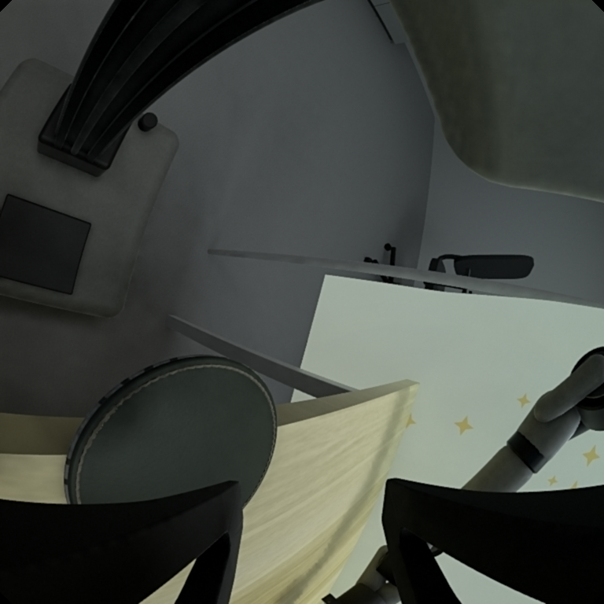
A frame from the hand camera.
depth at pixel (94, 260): 48.1 centimetres
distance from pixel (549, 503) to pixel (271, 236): 118.3 centimetres
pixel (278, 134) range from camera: 106.5 centimetres
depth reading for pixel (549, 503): 1.8 centimetres
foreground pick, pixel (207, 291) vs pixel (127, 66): pixel (127, 66)
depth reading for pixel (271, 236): 115.4 centimetres
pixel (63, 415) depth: 57.9 centimetres
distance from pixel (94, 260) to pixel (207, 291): 48.4 centimetres
